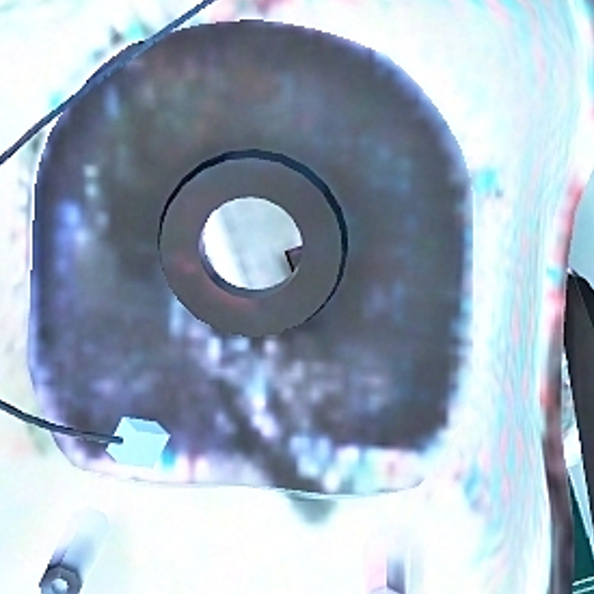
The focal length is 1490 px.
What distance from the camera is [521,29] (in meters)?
0.15

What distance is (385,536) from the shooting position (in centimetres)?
16.3

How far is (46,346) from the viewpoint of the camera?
17.3cm

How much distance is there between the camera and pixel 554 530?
0.14 meters

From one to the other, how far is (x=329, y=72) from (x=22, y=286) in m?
0.04

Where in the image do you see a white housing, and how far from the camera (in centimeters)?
(139, 519), 17.3 centimeters

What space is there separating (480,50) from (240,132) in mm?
29

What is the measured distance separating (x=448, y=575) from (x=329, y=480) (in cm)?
2.0

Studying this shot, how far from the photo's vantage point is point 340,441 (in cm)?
17.4

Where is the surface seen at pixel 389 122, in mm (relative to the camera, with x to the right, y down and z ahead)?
(10, -19, 165)

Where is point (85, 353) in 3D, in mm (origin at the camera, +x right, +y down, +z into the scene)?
(-24, 6, 173)

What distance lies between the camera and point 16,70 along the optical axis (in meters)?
0.16

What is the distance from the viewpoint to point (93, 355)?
0.17 metres

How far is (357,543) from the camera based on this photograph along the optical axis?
171mm
